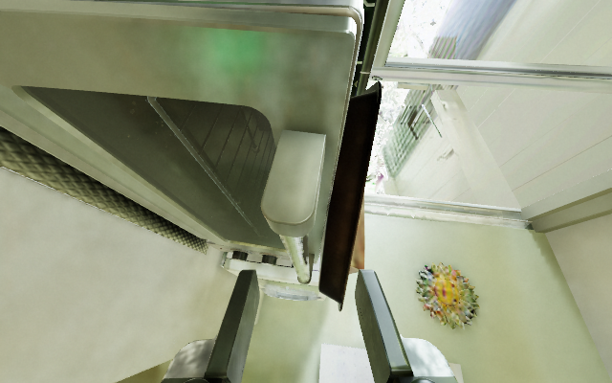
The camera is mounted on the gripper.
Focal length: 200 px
Input: State whether the point at (x=69, y=271) appears left or right of the gripper. Reply in plain English.
Output: left
Input: left or right to line up w/ the point at (x=66, y=217)? Reply in plain English.
Output: left
Input: Along the line the hand is pointing, how far ahead of the fingertips does the point at (x=281, y=47) lie? Reply in plain English.
Output: Approx. 12 millimeters.
Input: How far is the point at (x=69, y=271) from where the picture was taken? Reply in plain English.
Output: Roughly 205 millimeters.
Input: How far must the jaws travel forward to reach the level of the point at (x=66, y=217)? Reply in plain English.
Output: Roughly 96 millimeters.
